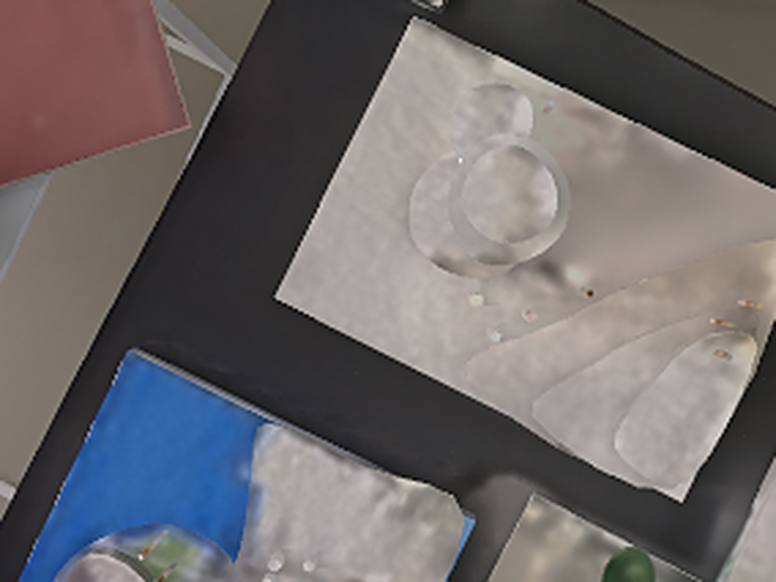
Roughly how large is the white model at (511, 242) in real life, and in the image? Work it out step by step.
True size ≈ 47.5 cm
Edge pixels: (342, 159), (756, 363)
Apparent size = √((756 − 342)² + (363 − 159)²) = 462 px
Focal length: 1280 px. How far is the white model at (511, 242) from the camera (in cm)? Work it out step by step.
Distance from the camera = focal length × true size / apparent size = 1280 × 47.5 / 462 = 131.6 cm
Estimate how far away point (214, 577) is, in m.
1.386
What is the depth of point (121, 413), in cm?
139.9
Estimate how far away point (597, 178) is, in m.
1.356
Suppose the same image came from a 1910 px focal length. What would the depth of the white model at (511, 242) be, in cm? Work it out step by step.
Distance from the camera = focal length × true size / apparent size = 1910 × 47.5 / 462 = 196.4 cm
